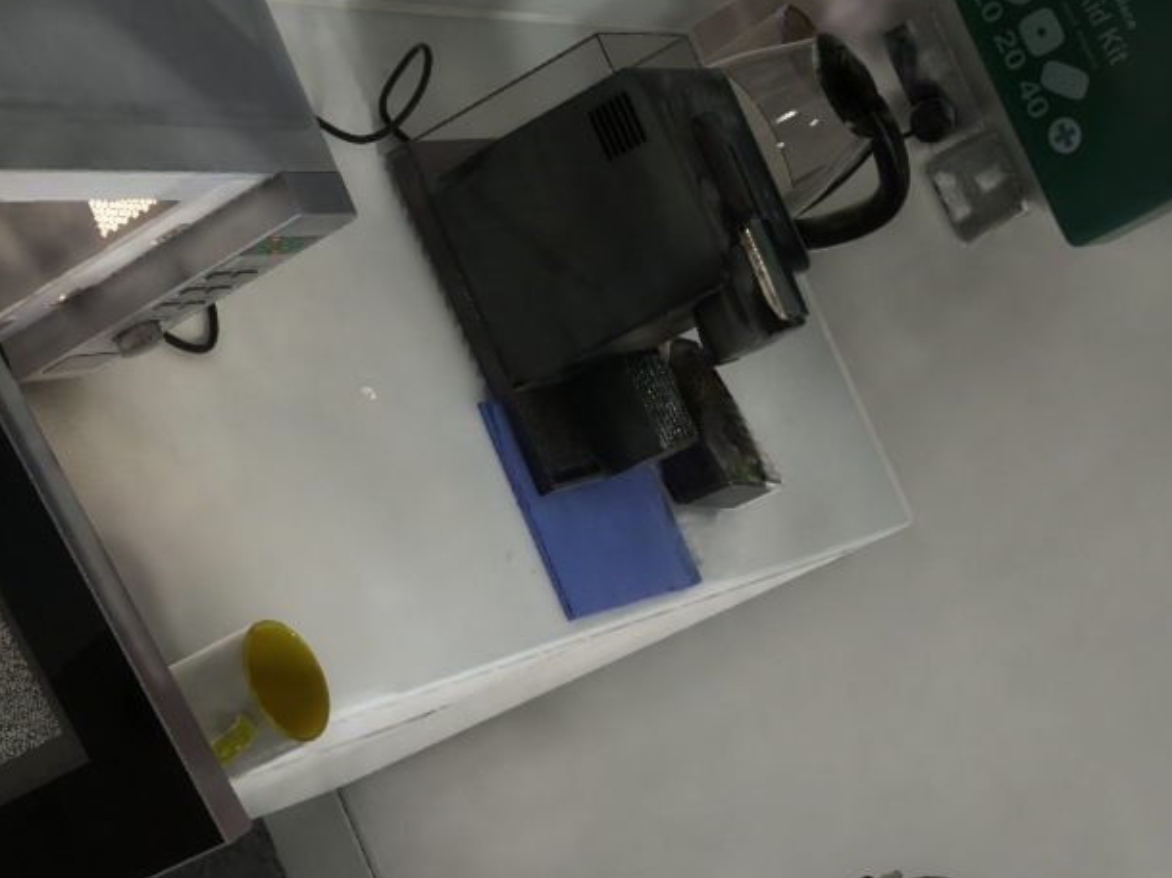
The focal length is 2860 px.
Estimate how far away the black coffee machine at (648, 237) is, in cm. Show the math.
Actual size ≈ 28.7 cm
Edges: (459, 324), (775, 179)
Apparent size = sqrt((775 - 459)^2 + (324 - 179)^2) = 348 px
Distance = focal length * actual size / apparent size = 2860 * 28.7 / 348 = 235.9 cm
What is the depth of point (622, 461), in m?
2.401
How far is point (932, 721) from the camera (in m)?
2.984
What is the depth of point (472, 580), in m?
2.205
